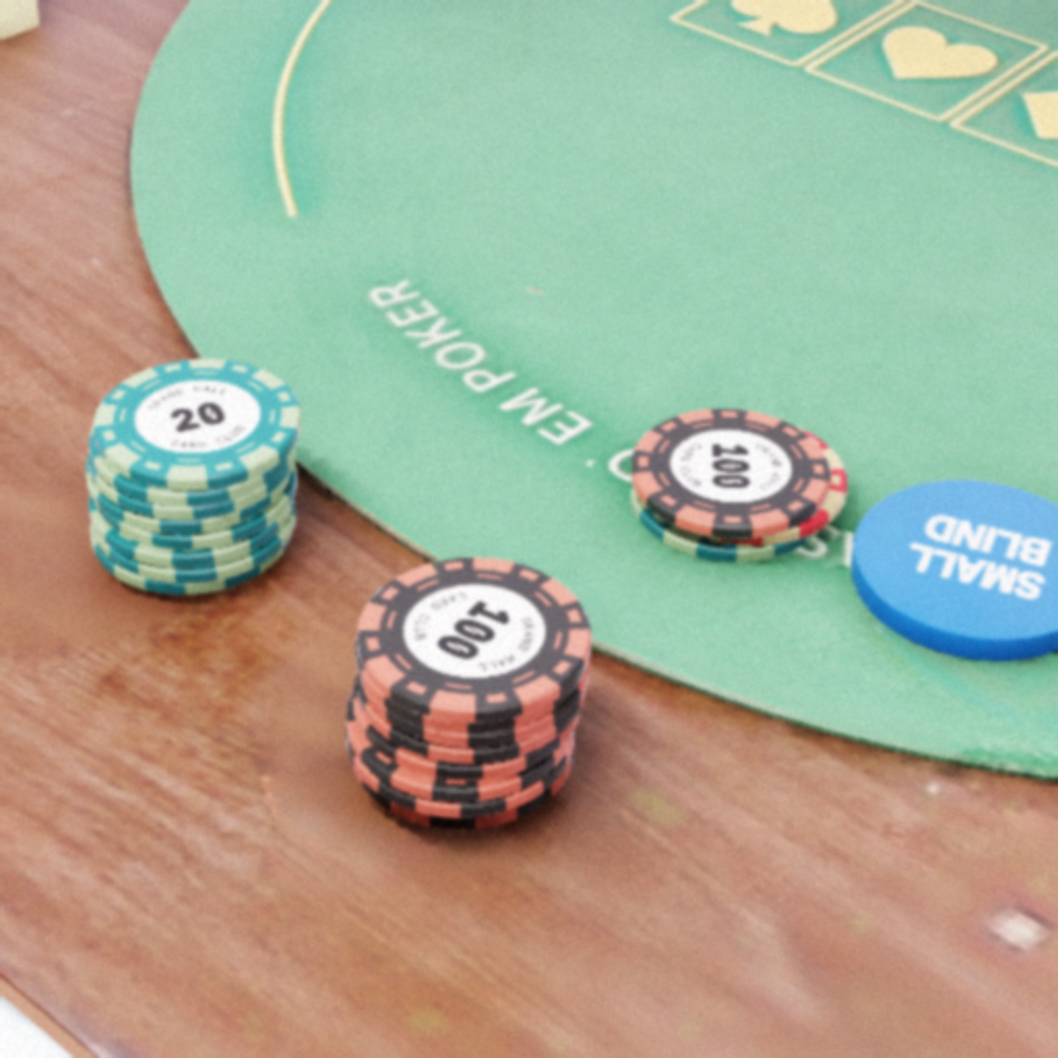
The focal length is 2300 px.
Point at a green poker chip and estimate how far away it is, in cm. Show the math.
Position in the image: (168, 434)
Endpoints: (93, 424), (301, 424)
Size in the image = 301 - 93 = 208 px
Physical size ~ 4.0 cm
Depth = focal length * physical size / size in the image = 2300 * 4.0 / 208 = 44.2 cm
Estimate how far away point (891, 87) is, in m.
0.60
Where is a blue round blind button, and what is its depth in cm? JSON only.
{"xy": [976, 558], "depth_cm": 44.3}
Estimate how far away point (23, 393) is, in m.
0.50
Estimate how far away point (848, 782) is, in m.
0.41
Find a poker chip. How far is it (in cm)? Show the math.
Position in the image: (480, 662)
Endpoints: (358, 640), (590, 640)
Size in the image = 590 - 358 = 232 px
Physical size ~ 3.9 cm
Depth = focal length * physical size / size in the image = 2300 * 3.9 / 232 = 38.7 cm
